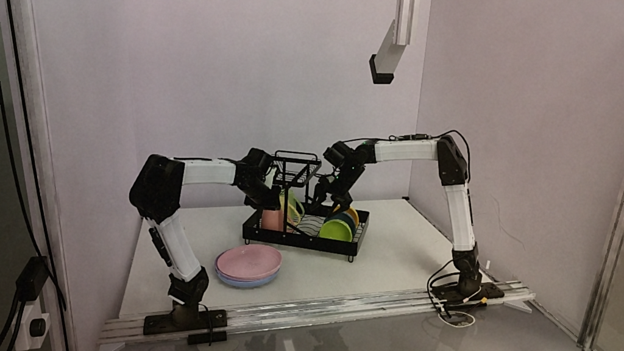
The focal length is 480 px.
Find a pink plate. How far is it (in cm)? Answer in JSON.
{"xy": [241, 259], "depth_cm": 152.4}
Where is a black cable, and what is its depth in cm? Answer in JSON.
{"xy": [63, 325], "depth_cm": 81.3}
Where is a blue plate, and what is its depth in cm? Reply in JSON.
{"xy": [244, 283], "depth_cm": 138.4}
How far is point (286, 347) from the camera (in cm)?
117.0
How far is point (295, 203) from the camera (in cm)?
182.0
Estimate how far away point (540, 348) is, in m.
1.211
